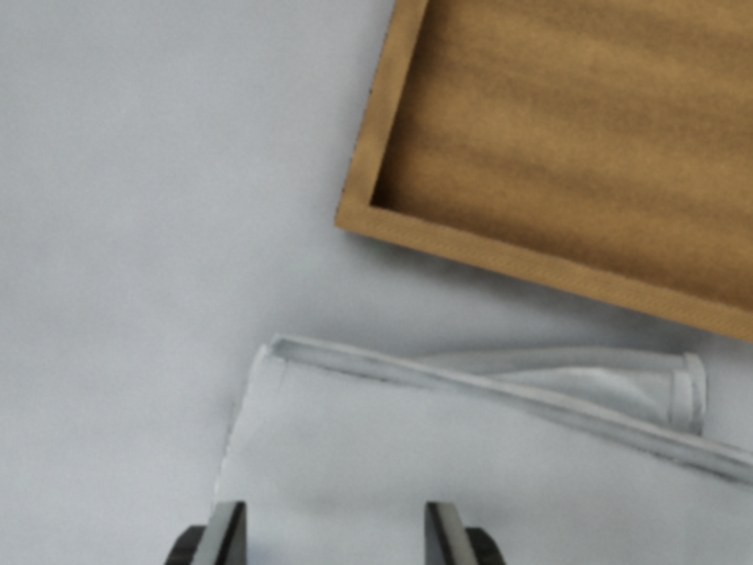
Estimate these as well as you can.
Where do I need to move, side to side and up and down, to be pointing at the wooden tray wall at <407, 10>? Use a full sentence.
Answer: The lateral and vertical move bringing the gripper in line with the wooden tray wall at <407, 10> is 0.8 inches right and 5.2 inches up.
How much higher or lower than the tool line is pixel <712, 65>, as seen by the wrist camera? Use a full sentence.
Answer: For the arm to point straight at pixel <712, 65>, its up/down shift in the gripper's own frame is 4.8 inches up.
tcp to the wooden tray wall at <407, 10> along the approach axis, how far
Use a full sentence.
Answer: The gripper's remaining advance to be level with the wooden tray wall at <407, 10> is 1.0 inches.
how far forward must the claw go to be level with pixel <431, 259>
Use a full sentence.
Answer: The forward offset of pixel <431, 259> from the gripper's fingertips along the gripper's axis is 2.2 inches.
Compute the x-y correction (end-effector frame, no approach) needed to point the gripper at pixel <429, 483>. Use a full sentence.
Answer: The end effector points straight at pixel <429, 483> after shifting 1.0 inches right and 0.2 inches up.
